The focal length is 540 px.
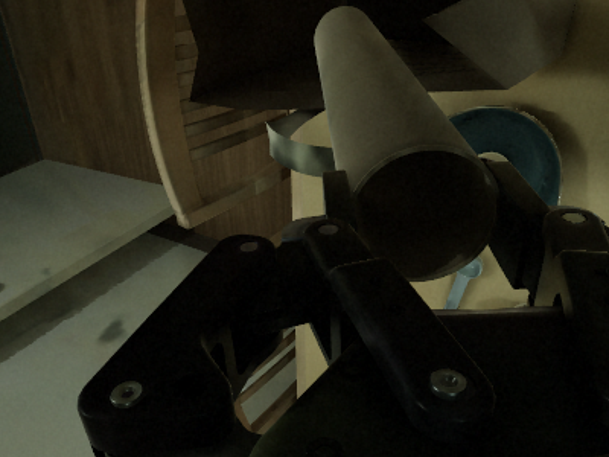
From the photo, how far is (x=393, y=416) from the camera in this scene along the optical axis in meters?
0.078

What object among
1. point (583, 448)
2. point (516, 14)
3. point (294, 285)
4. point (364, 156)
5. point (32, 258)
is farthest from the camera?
point (32, 258)

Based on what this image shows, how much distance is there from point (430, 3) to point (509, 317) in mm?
717

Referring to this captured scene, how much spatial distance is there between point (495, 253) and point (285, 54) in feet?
1.838

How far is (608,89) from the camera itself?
26.65 inches

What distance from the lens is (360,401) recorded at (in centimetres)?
8.1

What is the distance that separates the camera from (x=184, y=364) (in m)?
0.087

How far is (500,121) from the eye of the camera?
2.433 ft

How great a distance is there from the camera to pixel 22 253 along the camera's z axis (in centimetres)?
183.7

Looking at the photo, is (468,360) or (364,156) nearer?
(468,360)

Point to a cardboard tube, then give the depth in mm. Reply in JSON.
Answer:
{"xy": [420, 212], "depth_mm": 197}

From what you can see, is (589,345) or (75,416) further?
(75,416)

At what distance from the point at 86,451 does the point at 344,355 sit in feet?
4.942

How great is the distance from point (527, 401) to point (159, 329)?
0.062 meters

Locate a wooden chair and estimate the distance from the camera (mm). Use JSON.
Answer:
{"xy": [166, 150], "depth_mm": 961}

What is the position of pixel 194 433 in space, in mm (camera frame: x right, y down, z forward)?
(-17, 31, 79)

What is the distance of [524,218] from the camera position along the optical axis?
13.5 centimetres

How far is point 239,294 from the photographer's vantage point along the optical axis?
0.111 metres

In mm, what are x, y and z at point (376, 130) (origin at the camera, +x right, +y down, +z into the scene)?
(21, -29, 165)
